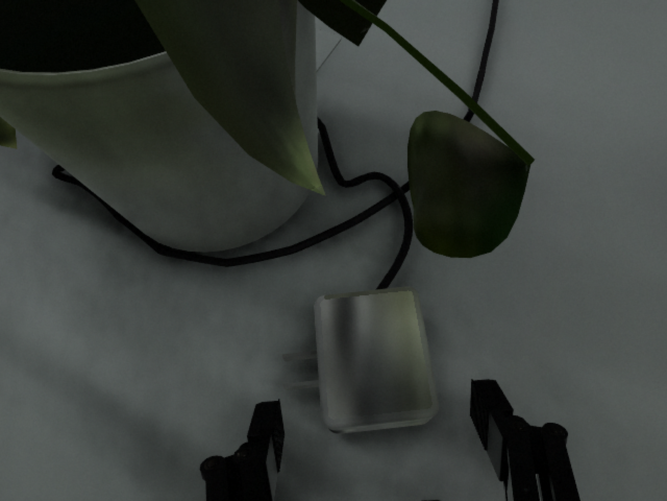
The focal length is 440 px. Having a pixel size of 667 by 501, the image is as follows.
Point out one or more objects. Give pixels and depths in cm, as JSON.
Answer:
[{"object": "small white charger", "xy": [394, 367], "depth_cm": 17.2}, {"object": "black cable", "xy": [322, 128], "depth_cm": 25.5}, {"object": "green potted plant", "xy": [243, 142], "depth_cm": 3.9}]

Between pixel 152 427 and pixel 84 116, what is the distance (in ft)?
0.447

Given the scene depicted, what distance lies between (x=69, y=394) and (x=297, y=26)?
0.190 metres

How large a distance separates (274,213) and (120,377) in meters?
0.106

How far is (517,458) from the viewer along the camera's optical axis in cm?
12.5

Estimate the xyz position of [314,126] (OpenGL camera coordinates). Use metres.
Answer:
(-0.009, 0.060, -0.214)

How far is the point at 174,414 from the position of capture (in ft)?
0.658

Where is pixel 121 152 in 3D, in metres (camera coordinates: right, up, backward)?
(-0.071, 0.033, -0.150)

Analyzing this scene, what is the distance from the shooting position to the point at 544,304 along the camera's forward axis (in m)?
0.211

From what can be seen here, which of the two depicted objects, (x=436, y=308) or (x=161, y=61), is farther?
(x=436, y=308)

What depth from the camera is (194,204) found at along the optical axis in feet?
0.610

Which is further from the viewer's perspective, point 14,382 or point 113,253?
point 113,253

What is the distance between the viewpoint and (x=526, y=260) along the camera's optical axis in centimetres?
22.2

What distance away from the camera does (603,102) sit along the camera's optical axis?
0.266 metres

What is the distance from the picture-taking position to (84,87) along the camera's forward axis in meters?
0.122

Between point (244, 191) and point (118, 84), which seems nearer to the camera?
point (118, 84)

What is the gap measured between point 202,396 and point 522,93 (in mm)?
256

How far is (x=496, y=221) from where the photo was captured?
0.366 feet
